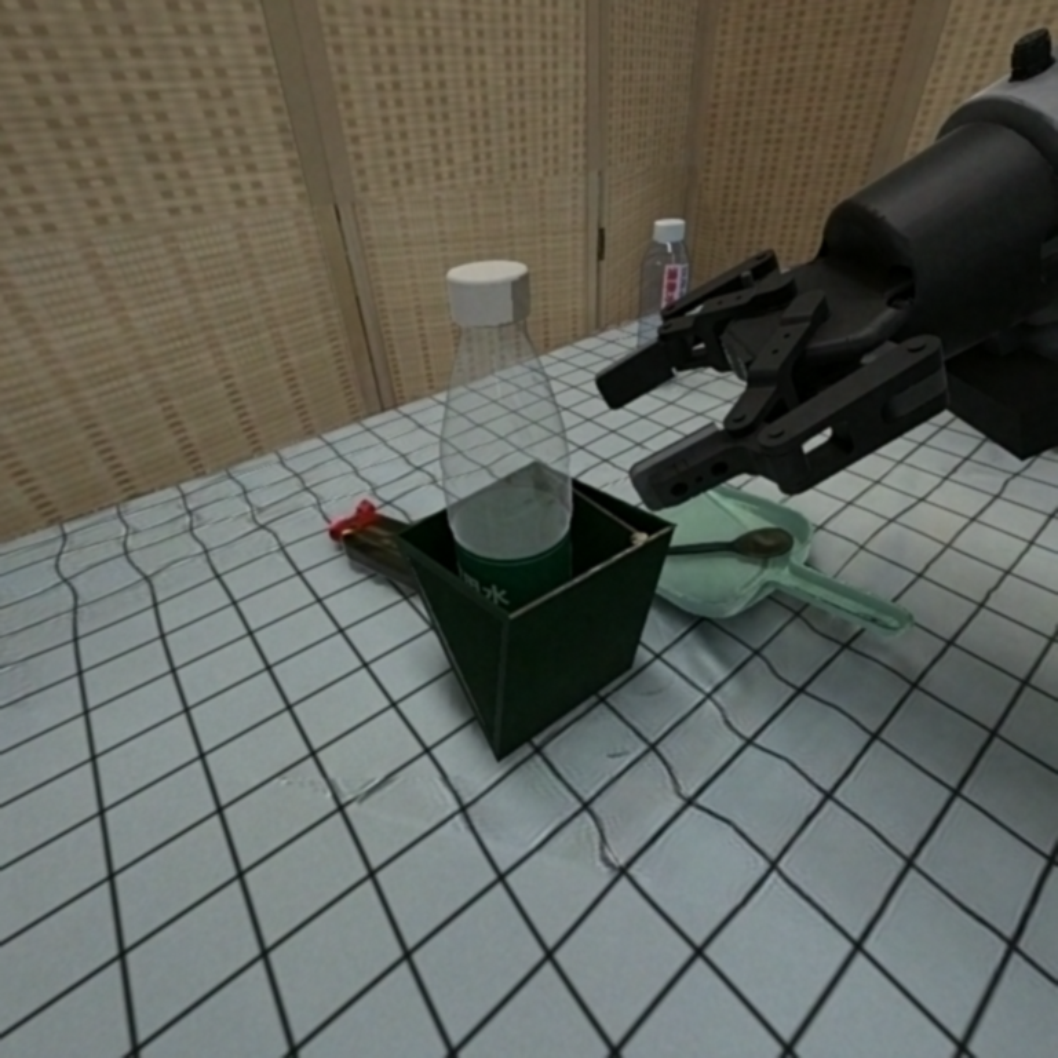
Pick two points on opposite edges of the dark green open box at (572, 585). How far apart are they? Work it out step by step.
Physical size ≈ 13.2 cm
Endpoints: (442, 649), (672, 537)
Size in pixels = √((672 − 442)² + (649 − 537)²) = 256 px
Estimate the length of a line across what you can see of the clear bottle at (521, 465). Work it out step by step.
Physical size ≈ 5.8 cm
Endpoints: (442, 472), (570, 461)
Size in pixels = √((570 − 442)² + (472 − 461)²) = 128 px
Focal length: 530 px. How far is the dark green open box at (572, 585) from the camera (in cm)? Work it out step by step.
Distance from the camera = focal length × physical size ÷ size in pixels = 530 × 13.2 ÷ 256 = 27.3 cm
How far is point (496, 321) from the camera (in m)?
0.197
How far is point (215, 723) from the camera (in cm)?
31.8
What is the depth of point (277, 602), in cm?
39.7
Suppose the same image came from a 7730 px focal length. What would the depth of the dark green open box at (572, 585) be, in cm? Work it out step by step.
Distance from the camera = focal length × physical size ÷ size in pixels = 7730 × 13.2 ÷ 256 = 398.6 cm
